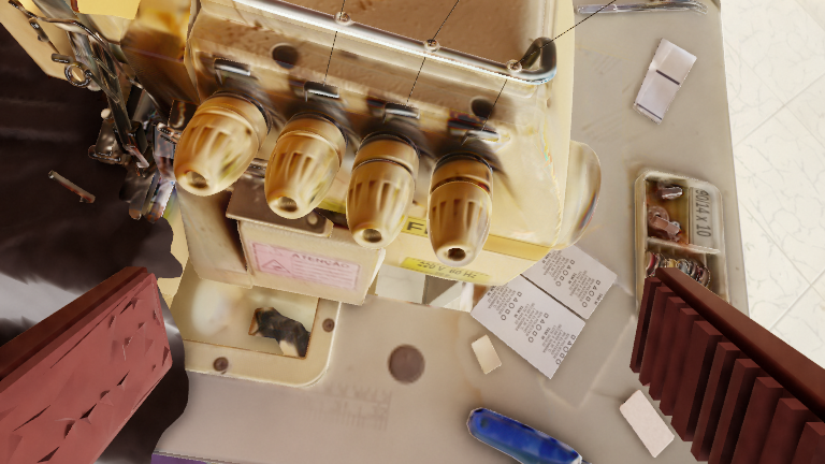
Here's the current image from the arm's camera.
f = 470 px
Input: Forward distance along the approach axis, fingertips to the blue thread snips located at (498, 432)? I need it in m. Return JSON.
Output: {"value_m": 0.169}
Input: Forward distance along the approach axis, fingertips to the label strip located at (518, 301)? I need it in m. Return JSON.
Output: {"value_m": 0.237}
Input: Forward distance along the approach axis, fingertips to the surface at (37, 38)? I need it in m. Return JSON.
Output: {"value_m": 0.101}
Input: Forward distance along the approach axis, fingertips to the surface at (314, 103)? I need it in m. Return JSON.
Output: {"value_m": 0.100}
Input: Forward distance along the approach axis, fingertips to the surface at (164, 45)? I need it in m. Return JSON.
Output: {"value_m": 0.092}
Input: distance left right from fingers to the blue thread snips located at (498, 432)? I need it in m. Return JSON. Use signs: + is right.
Output: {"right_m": 0.060}
Input: Can you see if the label strip located at (518, 301) is left of the fingertips? Return JSON.
Output: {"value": false}
